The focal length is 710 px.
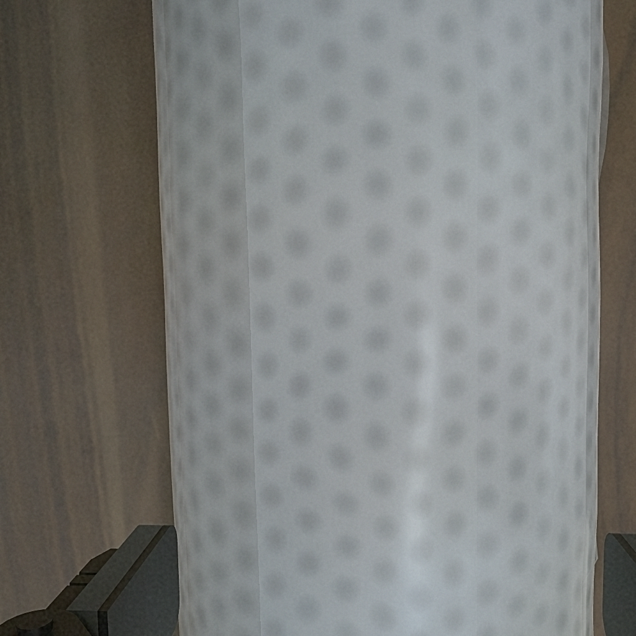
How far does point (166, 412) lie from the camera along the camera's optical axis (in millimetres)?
275

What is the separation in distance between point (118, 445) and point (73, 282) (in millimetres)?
65

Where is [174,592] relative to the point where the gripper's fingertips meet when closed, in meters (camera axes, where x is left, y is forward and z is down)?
(0.043, -0.005, 0.005)

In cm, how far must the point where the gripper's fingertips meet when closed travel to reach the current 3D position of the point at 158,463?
15.0

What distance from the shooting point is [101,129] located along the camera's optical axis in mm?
262

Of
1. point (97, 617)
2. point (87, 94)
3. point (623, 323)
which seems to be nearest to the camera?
point (97, 617)

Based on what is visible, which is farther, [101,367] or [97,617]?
[101,367]

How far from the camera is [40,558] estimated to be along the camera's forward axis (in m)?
0.278

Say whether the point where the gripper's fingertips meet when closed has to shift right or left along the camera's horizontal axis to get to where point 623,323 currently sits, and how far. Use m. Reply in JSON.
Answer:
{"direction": "right", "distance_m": 0.108}

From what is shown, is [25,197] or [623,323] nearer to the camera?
[25,197]

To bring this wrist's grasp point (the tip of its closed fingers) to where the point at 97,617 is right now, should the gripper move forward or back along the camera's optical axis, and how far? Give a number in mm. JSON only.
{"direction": "back", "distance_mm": 40}

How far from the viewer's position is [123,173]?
26.5cm

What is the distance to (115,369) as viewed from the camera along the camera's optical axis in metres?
0.272

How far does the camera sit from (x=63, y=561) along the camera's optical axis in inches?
10.97

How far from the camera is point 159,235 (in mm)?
268

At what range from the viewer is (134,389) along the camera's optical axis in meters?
0.273

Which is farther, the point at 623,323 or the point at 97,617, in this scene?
the point at 623,323

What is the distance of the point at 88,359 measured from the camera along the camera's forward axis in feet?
0.889

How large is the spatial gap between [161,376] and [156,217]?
61 mm

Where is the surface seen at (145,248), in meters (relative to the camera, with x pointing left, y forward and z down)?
(0.065, 0.268, -0.026)

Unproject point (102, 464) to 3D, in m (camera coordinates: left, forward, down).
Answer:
(0.084, 0.276, 0.057)

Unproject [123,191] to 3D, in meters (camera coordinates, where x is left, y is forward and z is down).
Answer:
(0.073, 0.265, -0.047)

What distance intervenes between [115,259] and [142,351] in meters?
0.037

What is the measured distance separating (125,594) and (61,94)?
0.202 meters

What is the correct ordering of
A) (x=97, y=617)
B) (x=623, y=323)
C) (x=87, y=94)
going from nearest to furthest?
1. (x=97, y=617)
2. (x=87, y=94)
3. (x=623, y=323)

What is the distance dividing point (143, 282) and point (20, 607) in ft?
0.452
